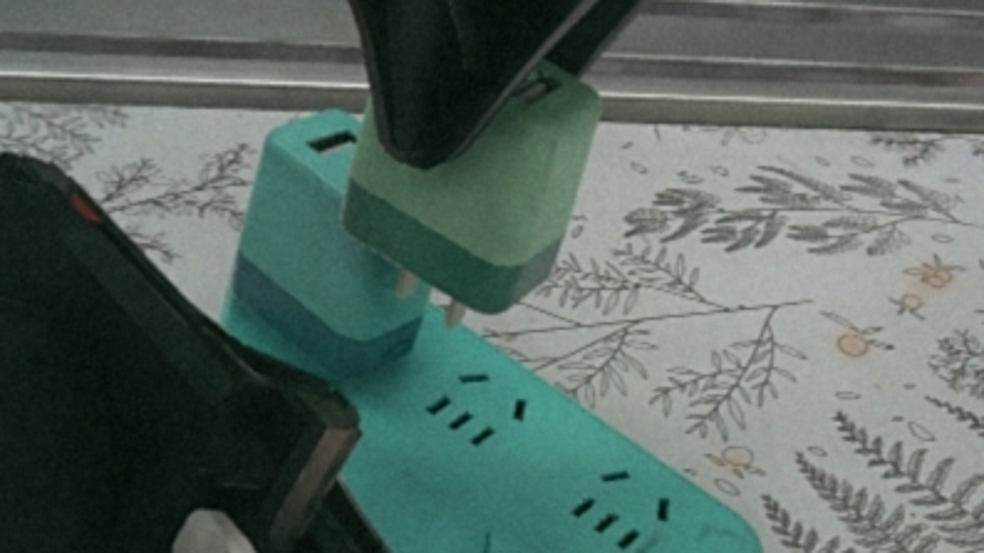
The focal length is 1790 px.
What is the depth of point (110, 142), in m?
0.490
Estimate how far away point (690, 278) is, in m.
0.507
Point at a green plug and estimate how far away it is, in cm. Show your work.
Location: (489, 226)
Edges: (353, 153), (570, 215)
Apparent size = sqrt((570 - 353)^2 + (215 - 153)^2) = 226 px
True size ≈ 4.4 cm
Distance from the camera = focal length * true size / apparent size = 1790 * 4.4 / 226 = 34.8 cm
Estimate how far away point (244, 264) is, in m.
0.408
